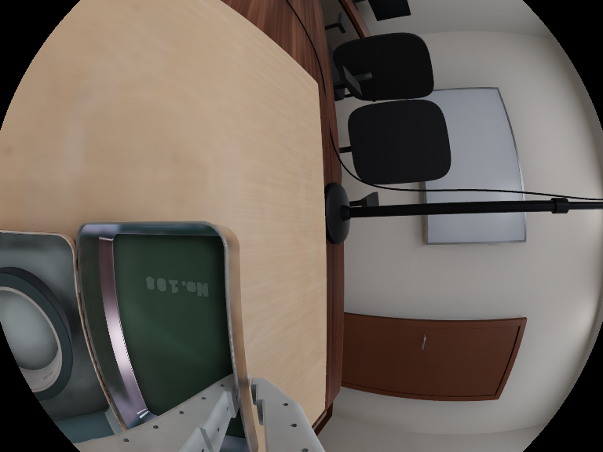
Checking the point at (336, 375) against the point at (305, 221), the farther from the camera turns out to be the point at (336, 375).
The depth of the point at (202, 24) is 0.123m.
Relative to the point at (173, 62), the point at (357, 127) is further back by 0.972m.
